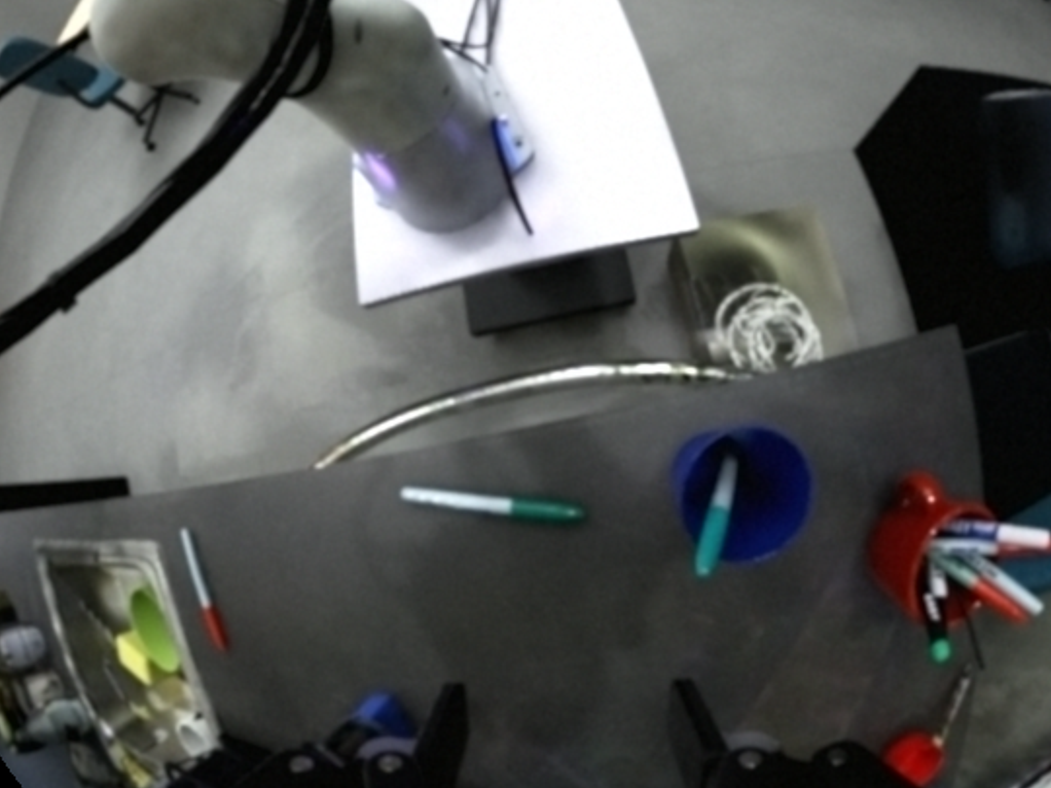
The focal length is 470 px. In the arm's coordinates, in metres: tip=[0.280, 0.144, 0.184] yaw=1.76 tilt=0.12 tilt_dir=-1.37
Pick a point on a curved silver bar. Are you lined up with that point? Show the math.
Curved silver bar: pixel (707, 378)
Going straight down, the gripper lands at: (600, 528)
Gap right in the image: about 0.098 m
Gap up in the image: about 0.119 m
Image right, in the arm's axes = (cos(yaw), sin(yaw)) = (cos(1.76), sin(1.76)) = (-0.188, 0.982)
Image up, in the arm's axes = (-sin(yaw), cos(yaw)) = (-0.982, -0.188)
Move = gap right * image right + gap up * image up = 0.098 * (-0.188, 0.982) + 0.119 * (-0.982, -0.188) = (-0.135, 0.074) m
Goal = tip + move = (0.280, 0.144) + (-0.135, 0.074) = (0.145, 0.218) m
Length of the move = sqrt((-0.135)^2 + 0.074^2) = 0.154 m
Lined up (within 0.02 m)? 0.154 >= 0.02, so no
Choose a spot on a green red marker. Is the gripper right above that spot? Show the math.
Green red marker: pixel (981, 588)
Going straight down, the gripper lands at: (600, 528)
Gap right in the image: about 0.283 m
Gap up in the image: about -0.047 m
Image right, in the arm's axes = (cos(yaw), sin(yaw)) = (cos(1.76), sin(1.76)) = (-0.188, 0.982)
Image up, in the arm's axes = (-sin(yaw), cos(yaw)) = (-0.982, -0.188)
Move = gap right * image right + gap up * image up = 0.283 * (-0.188, 0.982) + (-0.047) * (-0.982, -0.188) = (-0.007, 0.287) m
Goal = tip + move = (0.280, 0.144) + (-0.007, 0.287) = (0.273, 0.431) m
Length of the move = sqrt((-0.007)^2 + 0.287^2) = 0.287 m
Lined up (within 0.02 m)? 0.287 >= 0.02, so no
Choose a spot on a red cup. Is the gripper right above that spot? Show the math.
Red cup: pixel (896, 567)
Going straight down, the gripper lands at: (600, 528)
Gap right in the image: about 0.214 m
Gap up in the image: about -0.027 m
Image right, in the arm's axes = (cos(yaw), sin(yaw)) = (cos(1.76), sin(1.76)) = (-0.188, 0.982)
Image up, in the arm's axes = (-sin(yaw), cos(yaw)) = (-0.982, -0.188)
Move = gap right * image right + gap up * image up = 0.214 * (-0.188, 0.982) + (-0.027) * (-0.982, -0.188) = (-0.014, 0.215) m
Goal = tip + move = (0.280, 0.144) + (-0.014, 0.215) = (0.266, 0.359) m
Length of the move = sqrt((-0.014)^2 + 0.215^2) = 0.215 m
Lined up (within 0.02 m)? 0.215 >= 0.02, so no
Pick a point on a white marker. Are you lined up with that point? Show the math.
White marker: pixel (989, 532)
Going straight down, the gripper lands at: (600, 528)
Gap right in the image: about 0.280 m
Gap up in the image: about -0.004 m
Image right, in the arm's axes = (cos(yaw), sin(yaw)) = (cos(1.76), sin(1.76)) = (-0.188, 0.982)
Image up, in the arm's axes = (-sin(yaw), cos(yaw)) = (-0.982, -0.188)
Move = gap right * image right + gap up * image up = 0.280 * (-0.188, 0.982) + (-0.004) * (-0.982, -0.188) = (-0.049, 0.276) m
Goal = tip + move = (0.280, 0.144) + (-0.049, 0.276) = (0.231, 0.420) m
Length of the move = sqrt((-0.049)^2 + 0.276^2) = 0.280 m
Lined up (within 0.02 m)? 0.280 >= 0.02, so no
